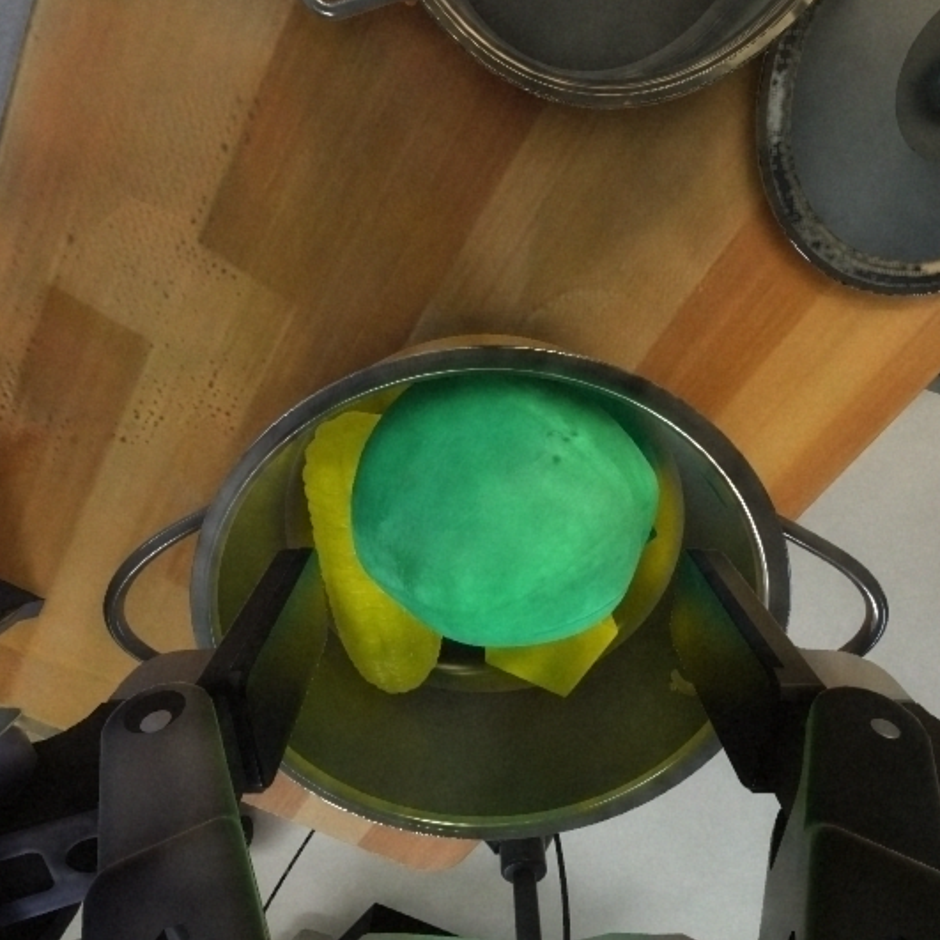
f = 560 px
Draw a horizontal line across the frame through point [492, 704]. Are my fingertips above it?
yes
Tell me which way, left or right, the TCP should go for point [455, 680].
left
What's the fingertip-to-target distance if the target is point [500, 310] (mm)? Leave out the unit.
79
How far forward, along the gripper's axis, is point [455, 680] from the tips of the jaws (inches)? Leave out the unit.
2.1
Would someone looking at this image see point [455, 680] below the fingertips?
yes
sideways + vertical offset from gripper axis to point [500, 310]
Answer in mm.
right by 2, then up by 47
